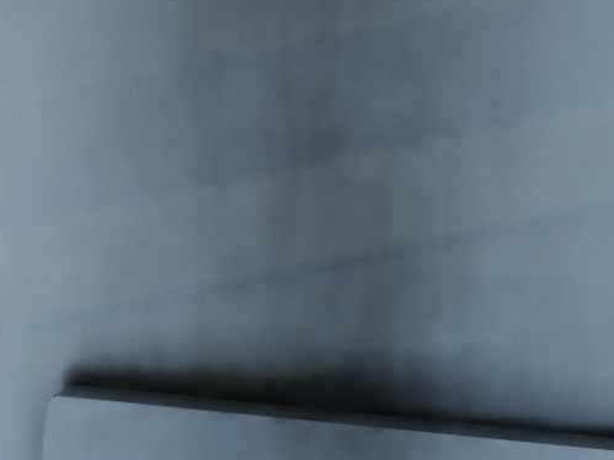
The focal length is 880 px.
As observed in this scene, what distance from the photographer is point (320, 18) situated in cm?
21.0

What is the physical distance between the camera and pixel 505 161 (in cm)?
21.0

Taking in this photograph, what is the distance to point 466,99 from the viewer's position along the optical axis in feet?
0.688

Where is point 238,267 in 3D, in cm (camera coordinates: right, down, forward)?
(-1.6, 0.9, 21.0)

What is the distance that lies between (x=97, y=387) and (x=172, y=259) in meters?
0.036

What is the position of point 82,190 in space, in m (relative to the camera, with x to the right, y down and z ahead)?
(-0.054, -0.009, 0.210)

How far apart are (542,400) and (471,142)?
64mm

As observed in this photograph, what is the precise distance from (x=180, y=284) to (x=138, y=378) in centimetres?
2.5

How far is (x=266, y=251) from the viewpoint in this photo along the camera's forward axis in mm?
210

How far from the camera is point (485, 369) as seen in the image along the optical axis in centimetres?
21.0

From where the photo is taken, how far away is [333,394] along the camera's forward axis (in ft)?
0.687

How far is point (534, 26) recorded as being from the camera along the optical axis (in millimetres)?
210

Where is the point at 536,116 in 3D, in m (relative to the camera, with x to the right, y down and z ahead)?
(0.054, -0.027, 0.210)

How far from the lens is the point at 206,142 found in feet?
0.688

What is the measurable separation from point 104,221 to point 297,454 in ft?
0.235

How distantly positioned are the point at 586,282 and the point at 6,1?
0.154 m

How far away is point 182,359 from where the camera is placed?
21.0cm

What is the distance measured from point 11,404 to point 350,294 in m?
0.086
